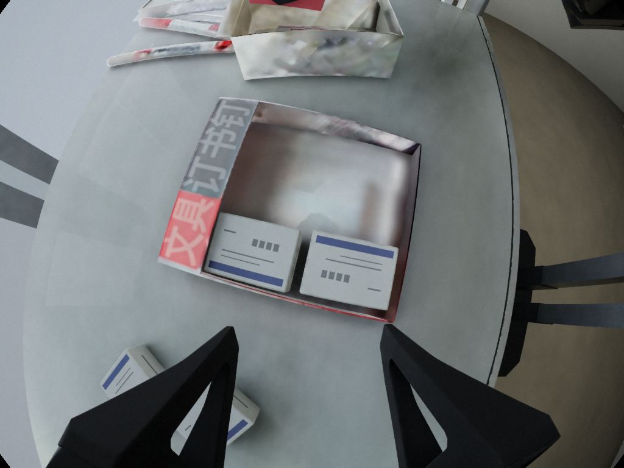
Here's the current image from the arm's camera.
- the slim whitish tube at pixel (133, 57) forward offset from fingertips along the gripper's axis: 21.2 cm
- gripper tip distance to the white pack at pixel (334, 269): 5.6 cm
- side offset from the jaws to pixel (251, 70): 5.2 cm to the left
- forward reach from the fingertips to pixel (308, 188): 10.9 cm
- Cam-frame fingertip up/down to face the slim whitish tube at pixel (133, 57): up
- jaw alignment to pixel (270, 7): 3.9 cm to the left; 21.6 cm up
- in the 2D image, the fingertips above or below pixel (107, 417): above
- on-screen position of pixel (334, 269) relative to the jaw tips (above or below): above
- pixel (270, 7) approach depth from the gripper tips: 19.9 cm
